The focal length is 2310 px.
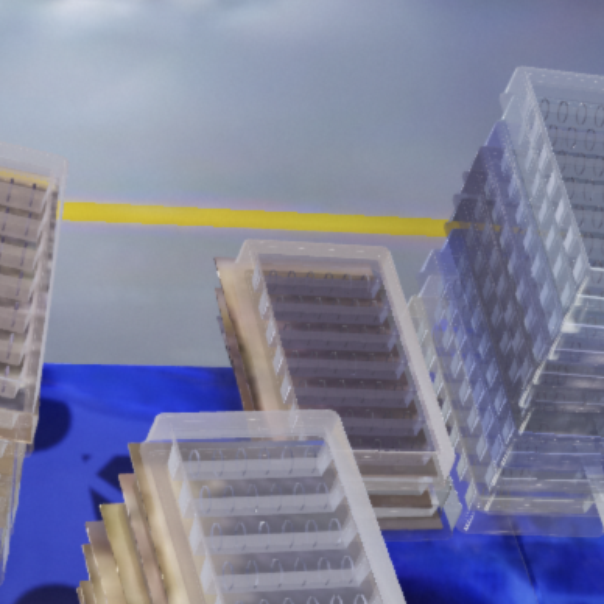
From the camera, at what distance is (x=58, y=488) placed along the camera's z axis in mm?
2604

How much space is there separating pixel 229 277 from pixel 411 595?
1.451 ft

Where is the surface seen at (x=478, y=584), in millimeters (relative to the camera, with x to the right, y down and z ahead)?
(205, 328, 2691)

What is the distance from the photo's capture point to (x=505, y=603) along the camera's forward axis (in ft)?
8.804

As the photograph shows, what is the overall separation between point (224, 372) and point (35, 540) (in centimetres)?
37.4

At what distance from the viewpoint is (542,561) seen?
9.008 feet

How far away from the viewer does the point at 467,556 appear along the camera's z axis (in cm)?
271.6

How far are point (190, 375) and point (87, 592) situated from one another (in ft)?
1.606

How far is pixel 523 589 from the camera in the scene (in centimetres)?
270.7

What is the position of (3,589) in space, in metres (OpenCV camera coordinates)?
(-0.321, 0.310, 2.486)

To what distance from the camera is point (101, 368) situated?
274.9 centimetres

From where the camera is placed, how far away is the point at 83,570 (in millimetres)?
2535

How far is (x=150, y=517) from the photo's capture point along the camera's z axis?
2.151 m

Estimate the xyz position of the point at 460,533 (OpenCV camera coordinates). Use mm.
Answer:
(187, 273, 2737)

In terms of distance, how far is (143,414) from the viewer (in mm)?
2718
